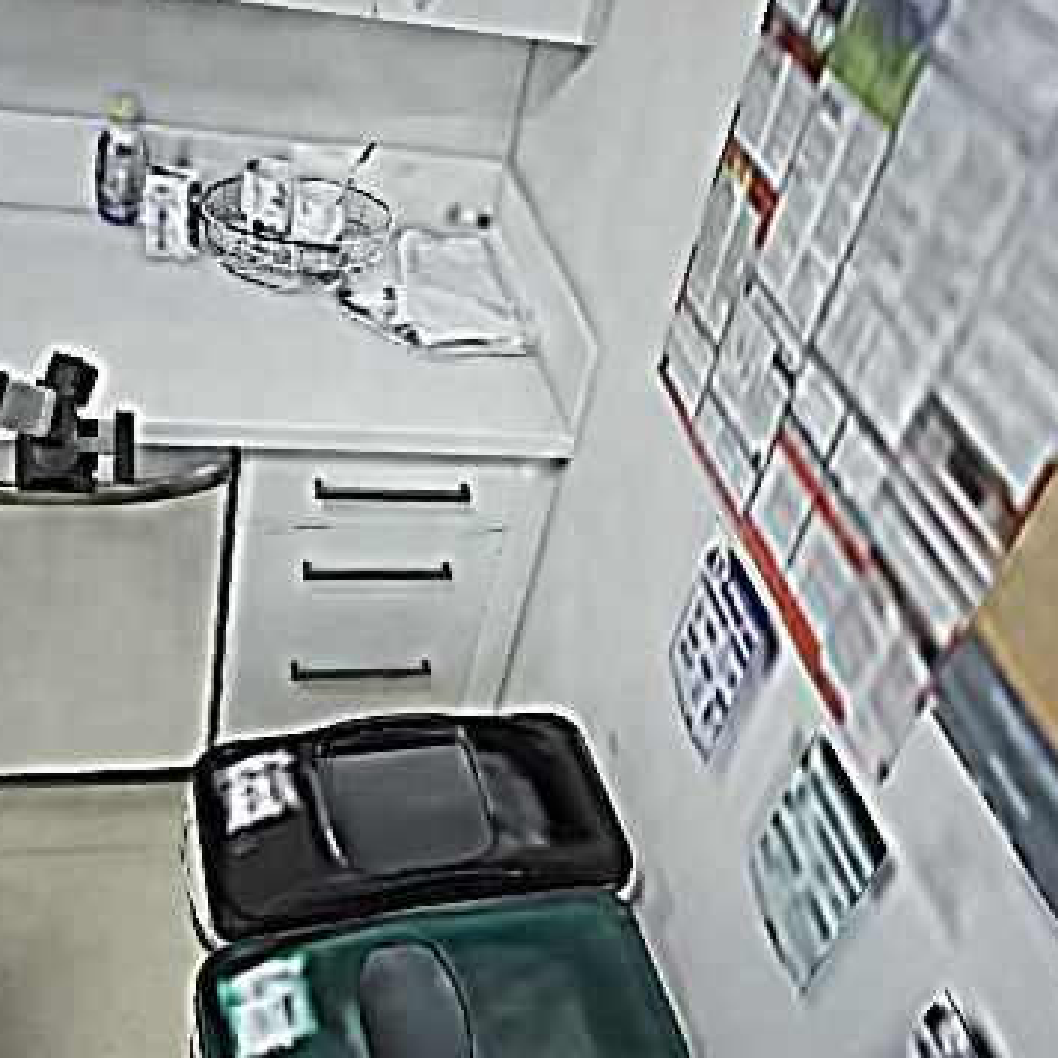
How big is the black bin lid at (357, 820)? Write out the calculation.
Physical span ≈ 53.1 cm
Opposite edges: (199, 841), (605, 789)
Span in the image = √((605 - 199)² + (841 - 789)²) = 409 px
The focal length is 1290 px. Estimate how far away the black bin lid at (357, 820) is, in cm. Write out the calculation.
Distance = focal length · physical span / span in the image = 1290 · 53.1 / 409 = 167.5 cm
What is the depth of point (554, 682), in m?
2.046
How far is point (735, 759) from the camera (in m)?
1.432
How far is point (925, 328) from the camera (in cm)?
109.9
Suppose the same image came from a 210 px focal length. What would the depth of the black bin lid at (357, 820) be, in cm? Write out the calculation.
Distance = focal length · physical span / span in the image = 210 · 53.1 / 409 = 27.3 cm
